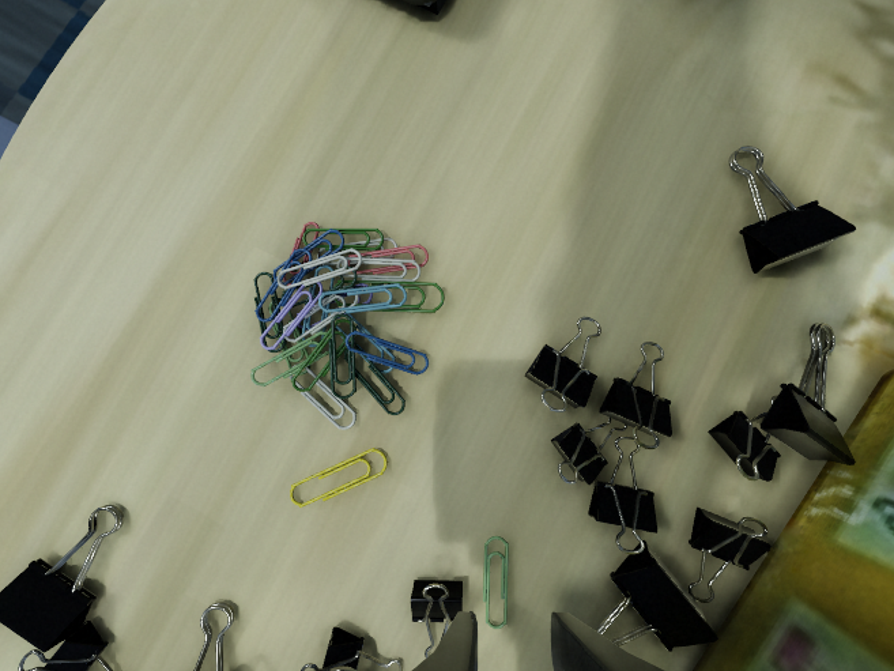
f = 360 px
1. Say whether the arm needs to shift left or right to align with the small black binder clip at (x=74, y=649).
It's left for the small black binder clip at (x=74, y=649).
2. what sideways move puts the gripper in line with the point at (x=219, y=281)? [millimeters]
Best guess: 119 millimeters left.
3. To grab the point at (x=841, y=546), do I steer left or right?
Right.
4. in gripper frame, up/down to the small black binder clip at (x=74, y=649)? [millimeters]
It's 27 millimeters down.
